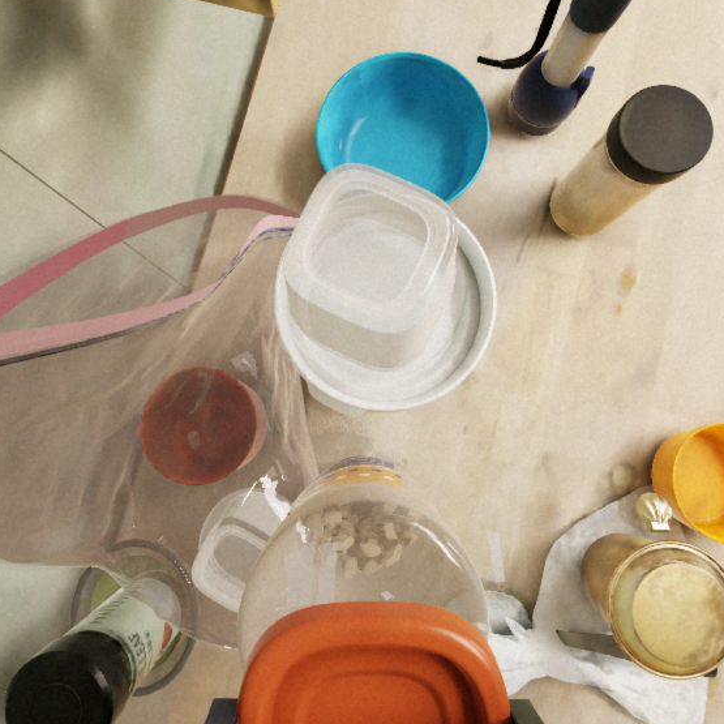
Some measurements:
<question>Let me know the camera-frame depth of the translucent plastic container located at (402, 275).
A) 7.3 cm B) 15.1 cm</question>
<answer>B)</answer>
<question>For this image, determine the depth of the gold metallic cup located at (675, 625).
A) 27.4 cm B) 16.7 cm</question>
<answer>A)</answer>
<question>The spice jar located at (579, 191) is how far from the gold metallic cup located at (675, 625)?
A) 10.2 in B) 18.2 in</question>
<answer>A)</answer>
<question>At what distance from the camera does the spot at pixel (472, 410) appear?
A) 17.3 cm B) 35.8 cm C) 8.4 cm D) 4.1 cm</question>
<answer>B)</answer>
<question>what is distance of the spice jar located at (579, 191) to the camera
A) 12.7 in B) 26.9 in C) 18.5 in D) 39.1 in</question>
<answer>A)</answer>
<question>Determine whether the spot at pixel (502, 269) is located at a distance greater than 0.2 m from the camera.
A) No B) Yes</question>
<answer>B)</answer>
